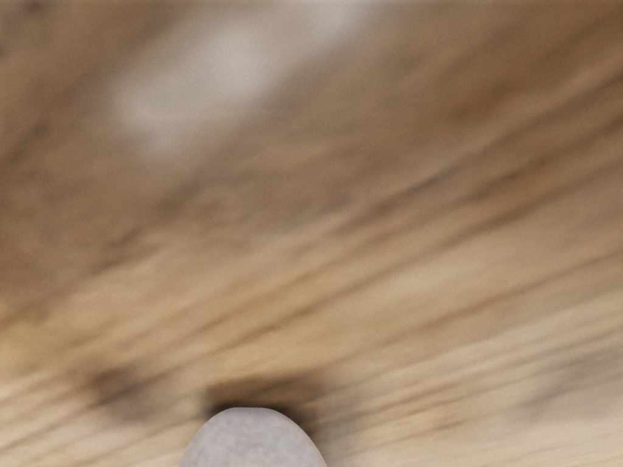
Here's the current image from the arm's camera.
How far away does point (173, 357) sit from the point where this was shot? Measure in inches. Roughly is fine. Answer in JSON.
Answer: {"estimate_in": 3}
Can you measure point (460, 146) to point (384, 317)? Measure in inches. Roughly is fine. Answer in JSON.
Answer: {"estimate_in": 1}
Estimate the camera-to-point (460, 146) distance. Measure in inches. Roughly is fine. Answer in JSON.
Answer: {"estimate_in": 2}
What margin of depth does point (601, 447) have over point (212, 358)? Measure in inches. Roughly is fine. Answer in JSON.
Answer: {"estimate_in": 1}
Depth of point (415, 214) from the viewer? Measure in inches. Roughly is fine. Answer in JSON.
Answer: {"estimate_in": 2}
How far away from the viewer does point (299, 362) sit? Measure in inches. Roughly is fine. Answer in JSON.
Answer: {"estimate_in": 3}
